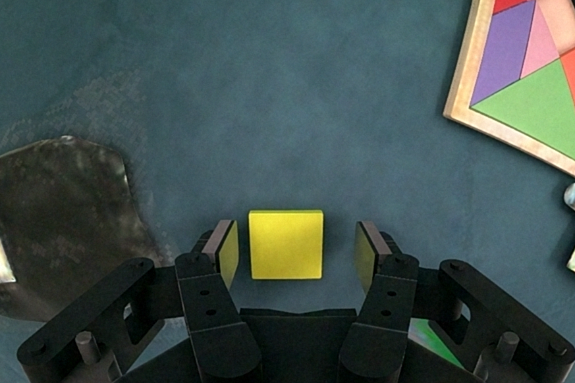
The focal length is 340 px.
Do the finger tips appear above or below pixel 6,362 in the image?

The finger tips appear above pixel 6,362 in the image.

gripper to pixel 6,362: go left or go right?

To reach pixel 6,362, the hand has to go left.

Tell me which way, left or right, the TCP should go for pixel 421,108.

With respect to the fingers, pixel 421,108 is located on the right.

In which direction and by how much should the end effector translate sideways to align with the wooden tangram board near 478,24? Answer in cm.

For the fingers to line up with the wooden tangram board, the hand should shift 8.9 cm right.

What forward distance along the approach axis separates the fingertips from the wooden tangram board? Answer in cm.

Ignoring sideways offset, the wooden tangram board is ahead of the fingertips along the gripper's axis by 1.2 cm.

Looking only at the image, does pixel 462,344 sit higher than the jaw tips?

No.

